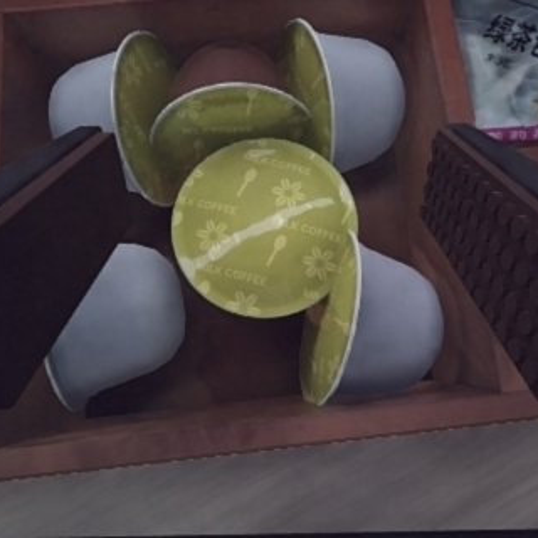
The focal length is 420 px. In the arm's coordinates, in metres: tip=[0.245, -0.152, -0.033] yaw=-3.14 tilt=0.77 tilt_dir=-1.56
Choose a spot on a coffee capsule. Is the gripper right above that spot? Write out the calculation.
Coffee capsule: pixel (313, 71)
Where the gripper would land: (277, 201)
Gap right in the image ≈ 0.010 m
Gap up in the image ≈ 0.036 m
Image right, in the arm's axes = (cos(yaw), sin(yaw)) = (cos(-3.14), sin(-3.14)) = (-1.000, -0.002)
Image up, in the arm's axes = (-sin(yaw), cos(yaw)) = (0.002, -1.000)
Move = gap right * image right + gap up * image up = 0.010 * (-1.000, -0.002) + 0.036 * (0.002, -1.000) = (-0.010, -0.036) m
Target = tip + move = (0.245, -0.152) + (-0.010, -0.036) = (0.235, -0.188) m
Length of the move = sqrt((-0.010)^2 + (-0.036)^2) = 0.037 m
Lined up (within 0.02 m)? 0.037 >= 0.02, so no
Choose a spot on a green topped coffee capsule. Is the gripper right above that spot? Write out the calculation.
Green topped coffee capsule: pixel (298, 210)
Where the gripper would land: (277, 201)
Gap right in the image ≈ 0.006 m
Gap up in the image ≈ -0.003 m
Image right, in the arm's axes = (cos(yaw), sin(yaw)) = (cos(-3.14), sin(-3.14)) = (-1.000, -0.002)
Image up, in the arm's axes = (-sin(yaw), cos(yaw)) = (0.002, -1.000)
Move = gap right * image right + gap up * image up = 0.006 * (-1.000, -0.002) + (-0.003) * (0.002, -1.000) = (-0.006, 0.003) m
Target = tip + move = (0.245, -0.152) + (-0.006, 0.003) = (0.239, -0.149) m
Length of the move = sqrt((-0.006)^2 + 0.003^2) = 0.007 m
Lined up (within 0.02 m)? 0.007 < 0.02, so yes
